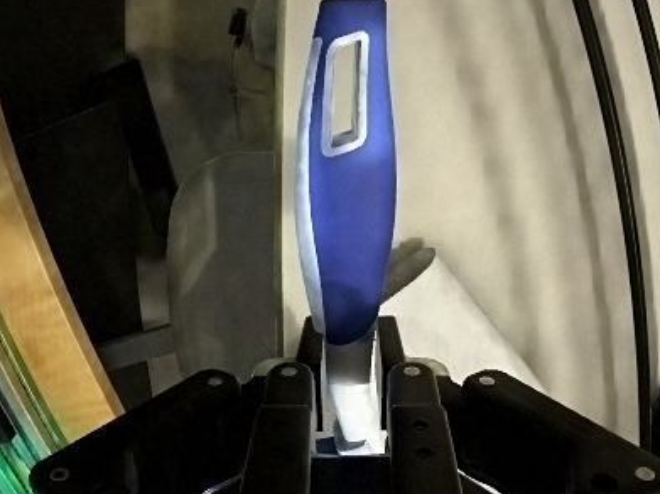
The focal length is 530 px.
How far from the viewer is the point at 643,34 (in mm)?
248

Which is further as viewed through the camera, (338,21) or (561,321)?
(561,321)

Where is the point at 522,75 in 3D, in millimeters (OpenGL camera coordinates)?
(114, 104, -293)

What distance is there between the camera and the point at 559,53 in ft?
0.954

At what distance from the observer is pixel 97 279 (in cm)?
117.6

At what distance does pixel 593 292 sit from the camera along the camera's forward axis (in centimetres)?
33.3

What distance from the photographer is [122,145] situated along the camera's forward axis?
1.102 meters

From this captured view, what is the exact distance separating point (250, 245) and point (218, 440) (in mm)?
456

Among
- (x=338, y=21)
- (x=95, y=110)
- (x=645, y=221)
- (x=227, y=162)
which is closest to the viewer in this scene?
(x=338, y=21)

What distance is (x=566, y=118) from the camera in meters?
0.302

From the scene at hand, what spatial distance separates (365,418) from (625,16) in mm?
298

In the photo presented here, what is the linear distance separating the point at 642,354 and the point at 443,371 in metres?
0.234

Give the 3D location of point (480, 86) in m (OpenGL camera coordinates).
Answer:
(0.087, 0.095, -0.294)

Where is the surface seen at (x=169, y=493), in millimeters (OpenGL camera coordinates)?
(-38, -57, -111)

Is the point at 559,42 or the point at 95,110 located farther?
the point at 95,110

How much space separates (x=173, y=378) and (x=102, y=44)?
81.4 centimetres

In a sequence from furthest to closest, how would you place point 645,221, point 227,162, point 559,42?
point 227,162, point 645,221, point 559,42

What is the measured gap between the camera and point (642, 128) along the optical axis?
30.6cm

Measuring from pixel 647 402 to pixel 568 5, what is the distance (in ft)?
0.874

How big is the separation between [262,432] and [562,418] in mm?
66

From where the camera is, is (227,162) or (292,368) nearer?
(292,368)

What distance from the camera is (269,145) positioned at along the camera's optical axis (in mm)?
1137

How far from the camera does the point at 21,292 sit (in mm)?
447
